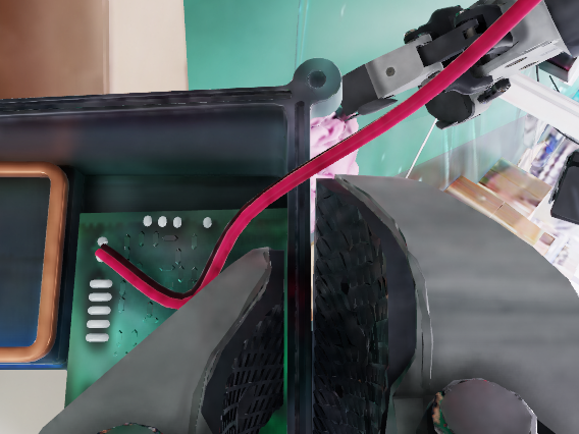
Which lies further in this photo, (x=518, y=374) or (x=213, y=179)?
(x=213, y=179)

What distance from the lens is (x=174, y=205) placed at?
12.8 cm

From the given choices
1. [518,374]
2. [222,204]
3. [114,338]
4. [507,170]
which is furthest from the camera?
[507,170]

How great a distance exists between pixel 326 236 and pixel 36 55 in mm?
204

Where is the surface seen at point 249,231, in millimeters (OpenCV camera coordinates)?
(-8, 3, 109)

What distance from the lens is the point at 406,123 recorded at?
0.920 meters

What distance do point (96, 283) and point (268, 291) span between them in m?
0.047

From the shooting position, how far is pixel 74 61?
0.700 ft

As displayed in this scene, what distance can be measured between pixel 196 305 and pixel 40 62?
191 mm

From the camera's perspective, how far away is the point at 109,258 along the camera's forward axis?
108 mm

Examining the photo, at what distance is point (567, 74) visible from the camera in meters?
1.321

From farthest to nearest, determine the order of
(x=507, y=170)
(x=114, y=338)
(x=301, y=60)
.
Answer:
(x=507, y=170)
(x=301, y=60)
(x=114, y=338)

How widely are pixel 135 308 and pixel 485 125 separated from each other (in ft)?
4.547

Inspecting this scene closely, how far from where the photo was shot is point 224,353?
6.8 cm

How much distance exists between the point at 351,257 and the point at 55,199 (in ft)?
0.255

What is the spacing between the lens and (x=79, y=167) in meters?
0.125

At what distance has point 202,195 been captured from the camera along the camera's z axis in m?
0.129

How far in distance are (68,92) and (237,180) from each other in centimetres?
12.6

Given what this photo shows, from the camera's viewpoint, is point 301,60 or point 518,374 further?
point 301,60

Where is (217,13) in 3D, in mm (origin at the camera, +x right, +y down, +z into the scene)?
(-55, -156, 439)

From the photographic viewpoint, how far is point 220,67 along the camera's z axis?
47.9 centimetres

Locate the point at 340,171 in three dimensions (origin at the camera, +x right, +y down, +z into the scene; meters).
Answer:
(0.063, -0.055, 0.692)

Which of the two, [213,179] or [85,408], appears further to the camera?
[213,179]
